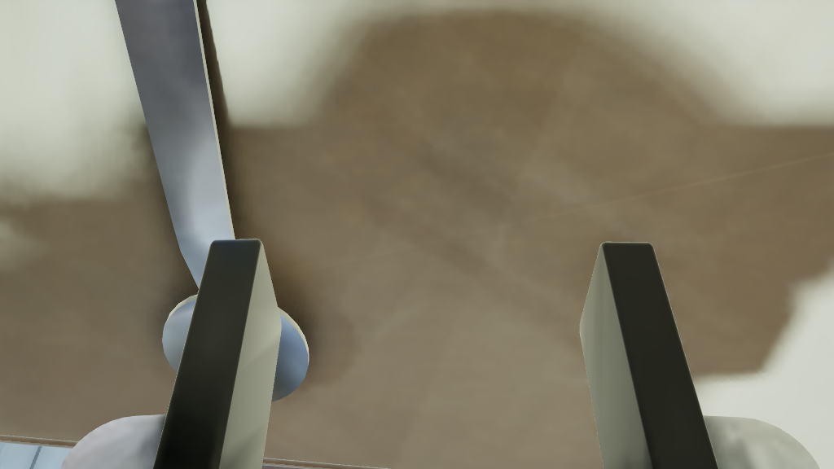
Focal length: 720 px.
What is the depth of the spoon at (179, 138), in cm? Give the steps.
True size ≈ 1.3 cm
Endpoints: (152, 145), (216, 129)
Size in pixels = √((216 - 152)² + (145 - 129)²) = 66 px
Depth = focal length × true size / size in pixels = 720 × 1.3 / 66 = 14.2 cm
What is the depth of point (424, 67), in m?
0.13
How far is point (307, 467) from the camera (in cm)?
23.2
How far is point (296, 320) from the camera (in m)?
0.18
